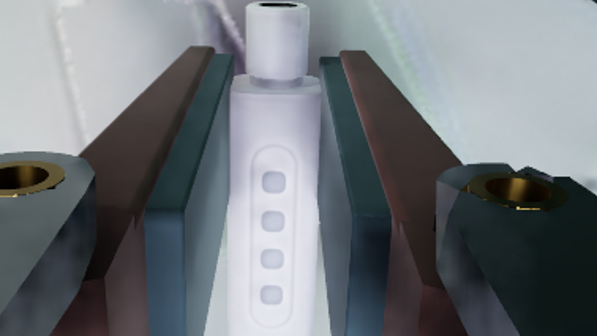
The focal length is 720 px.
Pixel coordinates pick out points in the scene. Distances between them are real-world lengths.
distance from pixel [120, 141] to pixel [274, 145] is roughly 4 centimeters
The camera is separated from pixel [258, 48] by 10 centimeters.
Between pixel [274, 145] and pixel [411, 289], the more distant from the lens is pixel [274, 145].
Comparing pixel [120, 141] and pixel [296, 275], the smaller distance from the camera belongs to pixel [120, 141].
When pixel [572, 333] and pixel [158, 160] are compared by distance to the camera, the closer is pixel [572, 333].
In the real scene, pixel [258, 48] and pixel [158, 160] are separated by 4 centimeters, point to point.
